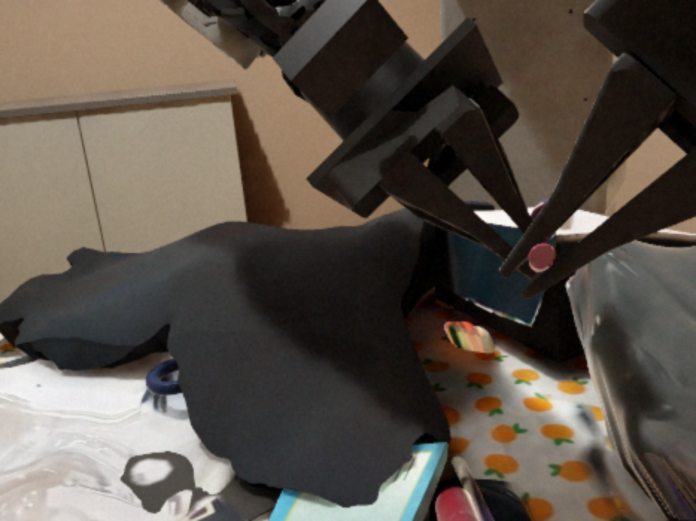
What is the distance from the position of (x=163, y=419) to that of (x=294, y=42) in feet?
0.855

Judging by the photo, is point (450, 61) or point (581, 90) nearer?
point (450, 61)

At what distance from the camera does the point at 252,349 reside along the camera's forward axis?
1.427 feet

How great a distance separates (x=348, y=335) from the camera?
43.1cm

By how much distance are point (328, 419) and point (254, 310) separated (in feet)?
0.362

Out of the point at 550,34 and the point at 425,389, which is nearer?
the point at 425,389

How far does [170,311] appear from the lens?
0.486 metres

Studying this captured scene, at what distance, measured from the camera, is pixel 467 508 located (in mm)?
298

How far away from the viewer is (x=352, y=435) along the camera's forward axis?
0.363 metres

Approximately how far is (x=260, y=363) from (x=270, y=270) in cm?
9.0

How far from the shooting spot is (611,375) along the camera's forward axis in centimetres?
34.3

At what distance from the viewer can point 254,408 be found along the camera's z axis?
0.403m

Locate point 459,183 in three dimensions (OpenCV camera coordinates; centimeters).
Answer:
(13.3, -9.1, 84.6)

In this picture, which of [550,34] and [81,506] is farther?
[550,34]

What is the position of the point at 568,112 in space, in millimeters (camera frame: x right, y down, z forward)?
(235, -158, 764)

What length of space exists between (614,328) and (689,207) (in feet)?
0.538

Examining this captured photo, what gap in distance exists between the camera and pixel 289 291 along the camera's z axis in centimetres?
47.0
